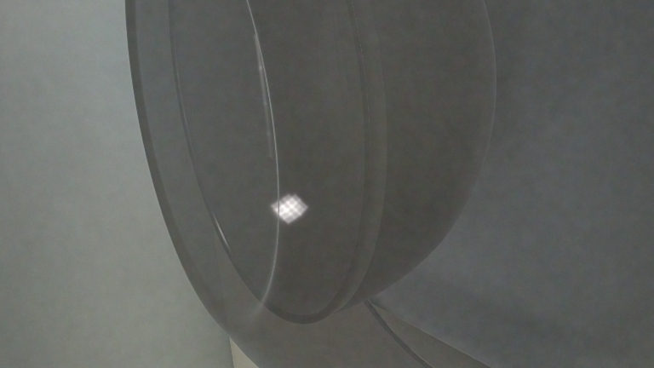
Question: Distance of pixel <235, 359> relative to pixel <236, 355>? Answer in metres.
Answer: Roughly 0.007 m.

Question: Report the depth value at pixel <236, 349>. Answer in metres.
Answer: Roughly 0.505 m.

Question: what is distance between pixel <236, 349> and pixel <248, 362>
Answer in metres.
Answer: Roughly 0.025 m.

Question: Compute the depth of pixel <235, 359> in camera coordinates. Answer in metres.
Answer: Roughly 0.513 m.

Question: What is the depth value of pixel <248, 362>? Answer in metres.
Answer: Roughly 0.484 m.

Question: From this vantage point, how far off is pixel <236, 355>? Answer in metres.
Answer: Roughly 0.508 m.

